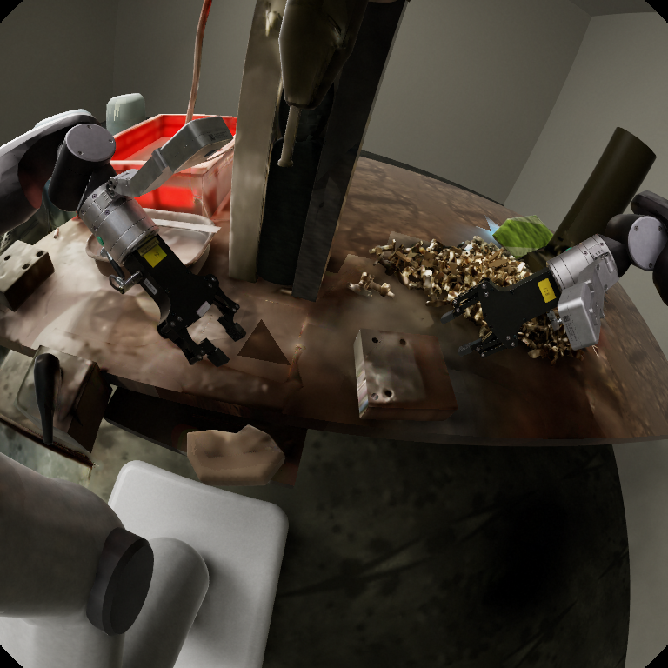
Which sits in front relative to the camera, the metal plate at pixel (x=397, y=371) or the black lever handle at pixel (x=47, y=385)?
black lever handle

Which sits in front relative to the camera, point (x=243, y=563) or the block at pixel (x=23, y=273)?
block at pixel (x=23, y=273)

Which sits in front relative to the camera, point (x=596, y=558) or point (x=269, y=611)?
point (x=269, y=611)

